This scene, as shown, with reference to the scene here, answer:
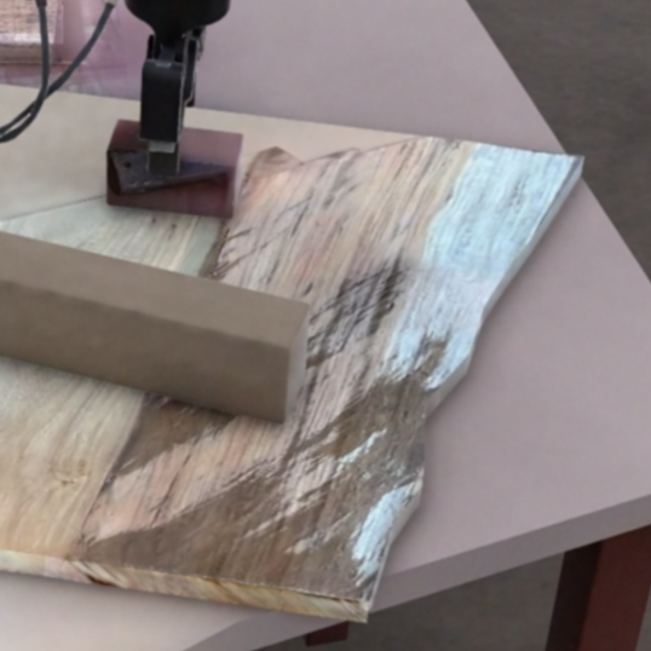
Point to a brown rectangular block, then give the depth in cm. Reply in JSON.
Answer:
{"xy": [149, 314], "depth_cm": 128.4}

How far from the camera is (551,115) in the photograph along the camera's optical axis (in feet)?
10.428

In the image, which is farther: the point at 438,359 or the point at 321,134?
the point at 321,134

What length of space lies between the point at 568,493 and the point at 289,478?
18.5 centimetres

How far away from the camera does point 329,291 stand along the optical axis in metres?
1.424

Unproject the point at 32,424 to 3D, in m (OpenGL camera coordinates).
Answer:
(-0.189, -0.063, -1.296)

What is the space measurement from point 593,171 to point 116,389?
1844mm

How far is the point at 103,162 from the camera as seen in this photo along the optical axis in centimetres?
152.6

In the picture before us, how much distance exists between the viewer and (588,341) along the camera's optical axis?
1.429 metres

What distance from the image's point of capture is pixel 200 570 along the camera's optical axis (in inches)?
47.53

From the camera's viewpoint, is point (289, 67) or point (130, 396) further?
point (289, 67)

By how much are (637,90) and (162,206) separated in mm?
1912

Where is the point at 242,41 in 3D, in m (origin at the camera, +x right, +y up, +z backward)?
(-0.071, 0.244, -1.711)

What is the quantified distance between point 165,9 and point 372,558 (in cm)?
40.4

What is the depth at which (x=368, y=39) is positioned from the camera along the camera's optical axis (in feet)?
5.673

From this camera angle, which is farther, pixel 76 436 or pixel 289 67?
pixel 289 67

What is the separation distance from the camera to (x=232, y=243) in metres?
1.459

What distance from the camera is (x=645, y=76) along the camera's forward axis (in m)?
3.290
